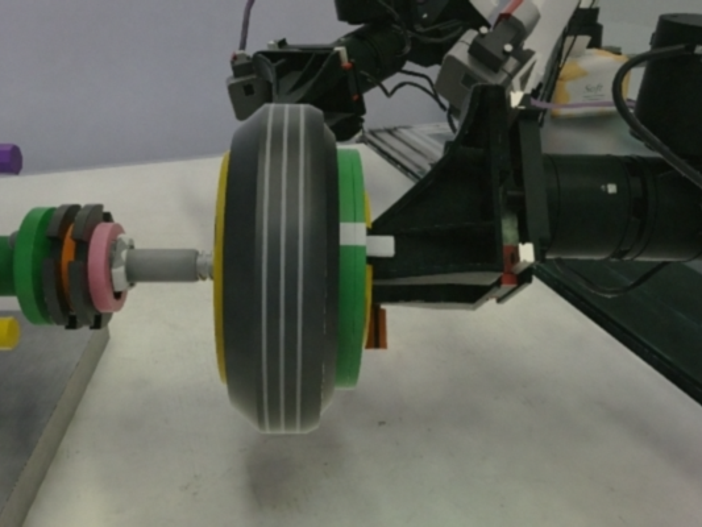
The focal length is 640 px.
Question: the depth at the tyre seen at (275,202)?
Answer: The photo places the tyre seen at (275,202) at a depth of 25.2 cm.

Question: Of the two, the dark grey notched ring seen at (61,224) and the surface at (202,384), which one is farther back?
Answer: Between the dark grey notched ring seen at (61,224) and the surface at (202,384), the one lying at greater depth is the surface at (202,384).

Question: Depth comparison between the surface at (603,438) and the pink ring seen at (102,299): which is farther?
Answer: Checking the surface at (603,438) against the pink ring seen at (102,299), the farther from the camera turns out to be the surface at (603,438).

